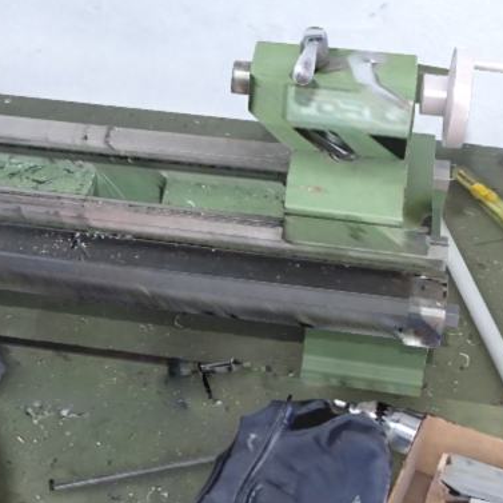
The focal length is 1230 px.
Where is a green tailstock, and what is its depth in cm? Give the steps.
Position in the image: (367, 96)
Endpoints: (360, 247), (386, 52)
Apparent span = √((386 - 360)² + (247 - 52)²) = 197 px
Real span ≈ 15.9 cm
Distance from the camera = focal length · real span / apparent span = 1230 · 15.9 / 197 = 99.3 cm
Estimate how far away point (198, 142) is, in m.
1.110
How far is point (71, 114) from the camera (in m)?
1.424
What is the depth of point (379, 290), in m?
1.000
